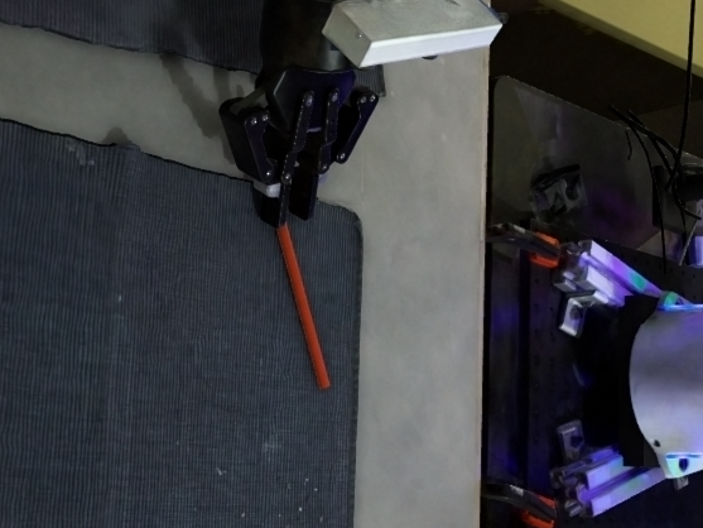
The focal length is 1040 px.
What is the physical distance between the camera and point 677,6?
6.074ft

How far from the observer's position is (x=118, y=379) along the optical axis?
2.241 ft

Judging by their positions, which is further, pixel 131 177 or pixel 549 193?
pixel 549 193

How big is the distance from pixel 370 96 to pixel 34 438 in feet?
1.110

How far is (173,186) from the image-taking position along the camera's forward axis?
731 mm

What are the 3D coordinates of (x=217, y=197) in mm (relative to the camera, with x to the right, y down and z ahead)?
(-97, -48, 755)

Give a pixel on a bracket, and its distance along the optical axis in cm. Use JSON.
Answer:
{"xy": [557, 192], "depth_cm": 105.2}

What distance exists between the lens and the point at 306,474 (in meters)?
0.780

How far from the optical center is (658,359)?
97.9 cm

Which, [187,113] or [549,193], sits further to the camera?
[549,193]

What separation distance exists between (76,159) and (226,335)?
0.162 m

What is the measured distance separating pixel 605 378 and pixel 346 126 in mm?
458

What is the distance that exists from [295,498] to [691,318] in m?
0.449

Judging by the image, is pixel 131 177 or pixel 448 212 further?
pixel 448 212

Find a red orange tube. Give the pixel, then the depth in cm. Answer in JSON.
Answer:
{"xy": [294, 283], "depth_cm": 78.7}

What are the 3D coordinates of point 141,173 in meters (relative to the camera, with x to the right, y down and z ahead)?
(-0.143, -0.061, 0.711)

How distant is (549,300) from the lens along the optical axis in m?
1.027

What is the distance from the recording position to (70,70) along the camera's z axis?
690 millimetres

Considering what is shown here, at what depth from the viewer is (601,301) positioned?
1.026m
